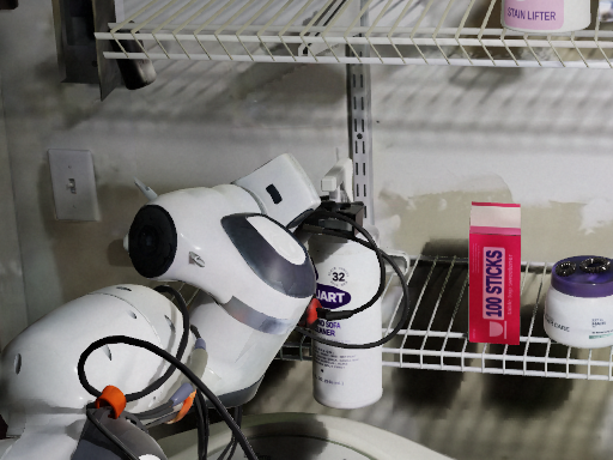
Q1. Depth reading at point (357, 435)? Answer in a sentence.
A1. Point (357, 435) sits about 2.02 m away.

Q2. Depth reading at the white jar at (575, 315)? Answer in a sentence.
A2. The white jar at (575, 315) sits about 1.85 m away.

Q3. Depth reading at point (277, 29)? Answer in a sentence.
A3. Point (277, 29) sits about 1.83 m away.

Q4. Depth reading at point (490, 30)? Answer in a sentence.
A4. Point (490, 30) sits about 1.77 m away.

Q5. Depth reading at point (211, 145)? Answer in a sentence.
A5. Point (211, 145) sits about 2.21 m away.

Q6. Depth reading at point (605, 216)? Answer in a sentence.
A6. Point (605, 216) sits about 2.12 m away.

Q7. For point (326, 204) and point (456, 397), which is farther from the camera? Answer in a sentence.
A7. It's point (456, 397).

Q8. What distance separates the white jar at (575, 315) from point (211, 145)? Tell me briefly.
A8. Estimated: 0.62 m.

